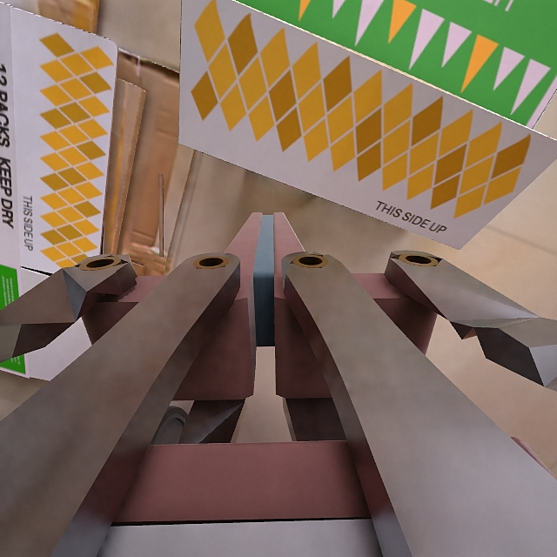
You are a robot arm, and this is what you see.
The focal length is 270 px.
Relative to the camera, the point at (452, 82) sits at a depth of 22 cm.
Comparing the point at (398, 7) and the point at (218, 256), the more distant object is the point at (398, 7).
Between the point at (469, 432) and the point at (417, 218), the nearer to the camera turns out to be the point at (469, 432).
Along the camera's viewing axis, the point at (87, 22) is 31 cm out.
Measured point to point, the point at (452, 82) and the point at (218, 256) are 28 cm apart.
